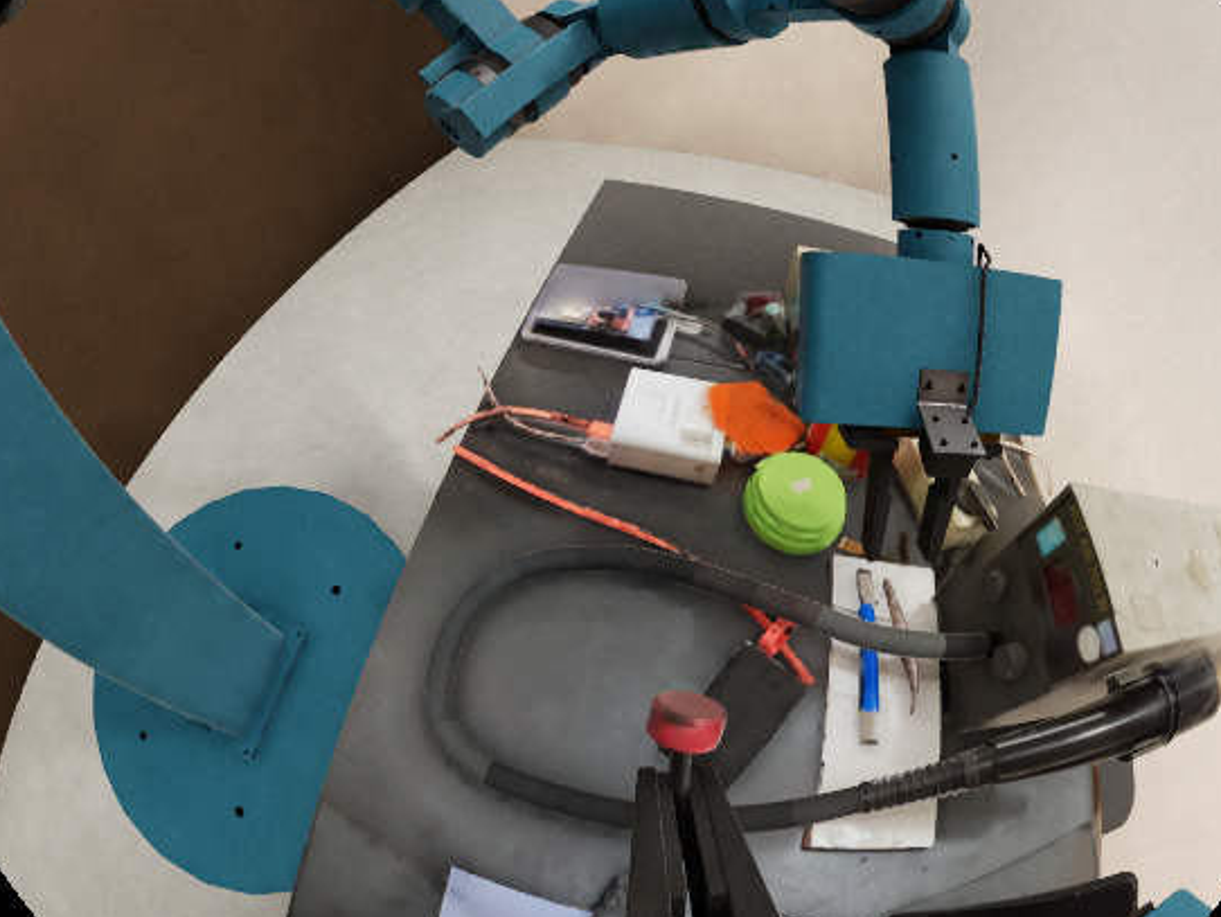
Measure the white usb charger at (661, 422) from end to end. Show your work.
Physical span ≈ 8.5 cm
Opposite edges: (617, 414), (722, 435)
Span in the image = √((722 - 617)² + (435 - 414)²) = 107 px
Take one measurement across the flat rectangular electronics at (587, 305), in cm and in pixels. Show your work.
Physical span ≈ 15.1 cm
Opposite edges: (538, 296), (675, 323)
Span in the image = √((675 - 538)² + (323 - 296)²) = 140 px
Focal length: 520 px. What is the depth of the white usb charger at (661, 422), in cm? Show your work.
Depth = focal length · physical span / span in the image = 520 · 8.5 / 107 = 41.3 cm
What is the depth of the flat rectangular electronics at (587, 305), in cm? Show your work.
Depth = focal length · physical span / span in the image = 520 · 15.1 / 140 = 56.1 cm
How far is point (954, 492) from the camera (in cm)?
24.4
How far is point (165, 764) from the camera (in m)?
0.365
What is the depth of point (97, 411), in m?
0.809
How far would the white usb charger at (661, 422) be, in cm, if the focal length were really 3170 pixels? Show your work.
Depth = focal length · physical span / span in the image = 3170 · 8.5 / 107 = 251.8 cm
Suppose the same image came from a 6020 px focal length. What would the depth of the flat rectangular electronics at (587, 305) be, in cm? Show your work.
Depth = focal length · physical span / span in the image = 6020 · 15.1 / 140 = 649.3 cm
